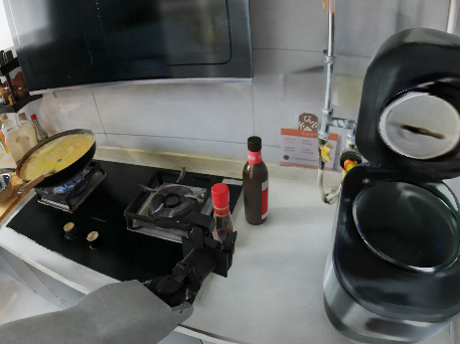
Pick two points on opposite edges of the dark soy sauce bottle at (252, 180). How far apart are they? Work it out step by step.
True span: about 6.2 cm
Edge pixels: (242, 180), (268, 180)
Span in pixels = 268 - 242 = 26 px
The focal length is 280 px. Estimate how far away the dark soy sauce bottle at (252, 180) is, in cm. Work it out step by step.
Depth = focal length * true span / span in pixels = 280 * 6.2 / 26 = 66.8 cm
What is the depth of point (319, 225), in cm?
72.1
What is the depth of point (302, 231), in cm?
71.2
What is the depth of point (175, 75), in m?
0.679
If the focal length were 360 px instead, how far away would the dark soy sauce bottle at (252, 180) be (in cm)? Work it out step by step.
Depth = focal length * true span / span in pixels = 360 * 6.2 / 26 = 85.8 cm
